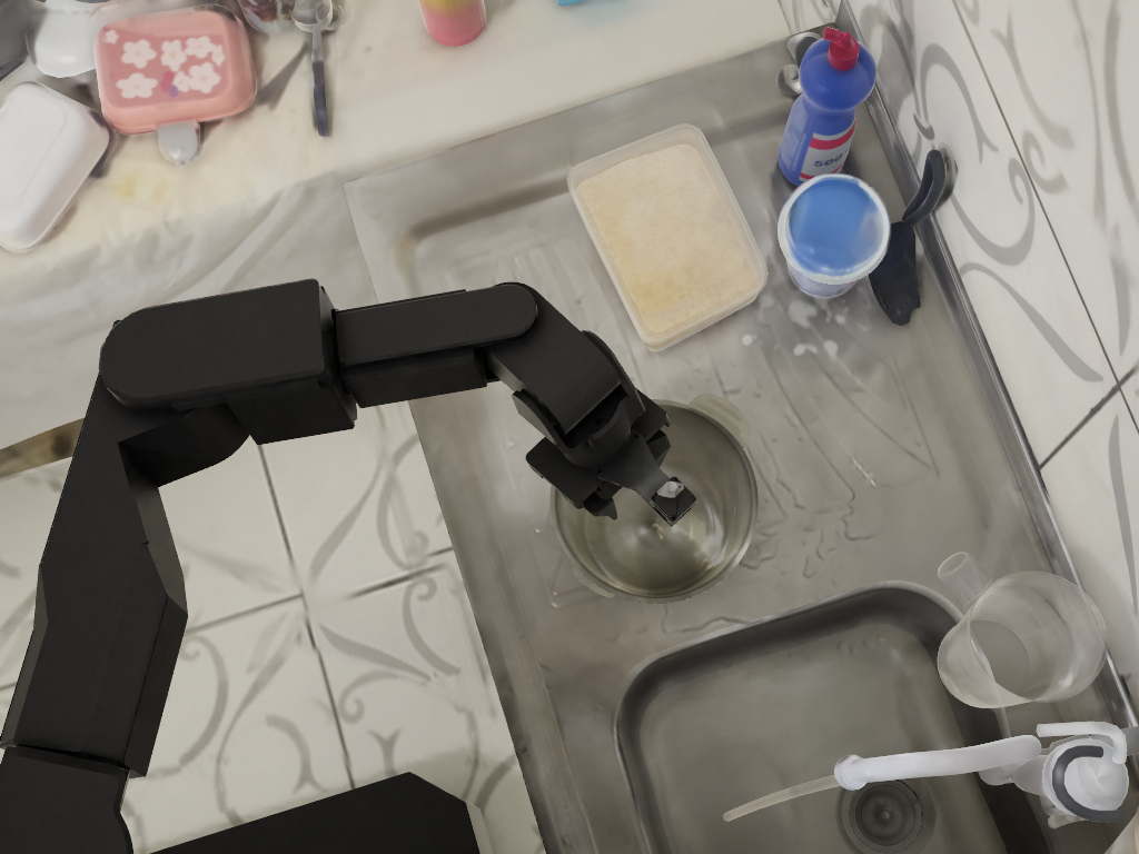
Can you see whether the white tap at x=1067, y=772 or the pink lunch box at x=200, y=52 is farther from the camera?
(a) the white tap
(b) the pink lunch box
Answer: b
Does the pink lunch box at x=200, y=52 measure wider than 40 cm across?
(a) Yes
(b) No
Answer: b
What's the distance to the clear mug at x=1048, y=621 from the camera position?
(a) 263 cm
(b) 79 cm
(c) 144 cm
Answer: c
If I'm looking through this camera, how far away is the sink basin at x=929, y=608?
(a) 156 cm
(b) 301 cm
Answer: a
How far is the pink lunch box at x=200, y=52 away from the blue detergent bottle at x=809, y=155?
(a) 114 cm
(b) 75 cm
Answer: b
